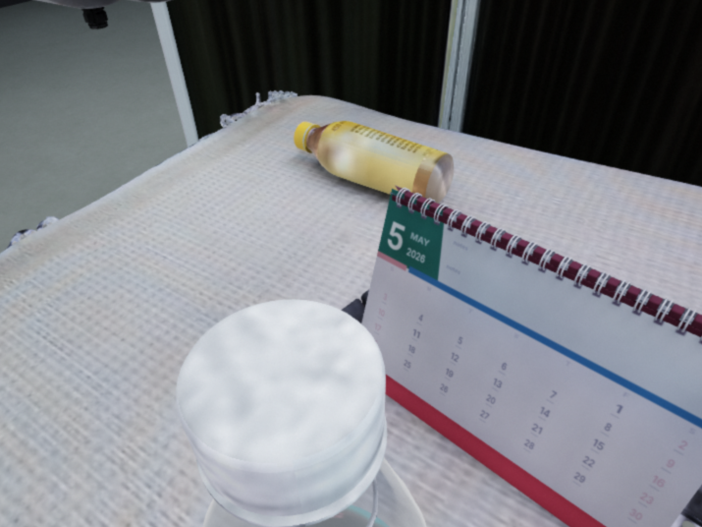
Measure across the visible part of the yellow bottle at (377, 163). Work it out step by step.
True size ≈ 5.8 cm
Edge pixels: (370, 187), (387, 133)
Apparent size = √((387 − 370)² + (187 − 133)²) = 57 px
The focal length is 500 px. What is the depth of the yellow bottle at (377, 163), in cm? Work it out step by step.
Distance from the camera = focal length × true size / apparent size = 500 × 5.8 / 57 = 50.9 cm
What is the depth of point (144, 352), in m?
0.39
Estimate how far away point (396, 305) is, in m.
0.32
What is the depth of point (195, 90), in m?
1.04
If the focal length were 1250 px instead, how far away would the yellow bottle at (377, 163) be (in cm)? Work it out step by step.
Distance from the camera = focal length × true size / apparent size = 1250 × 5.8 / 57 = 127.2 cm
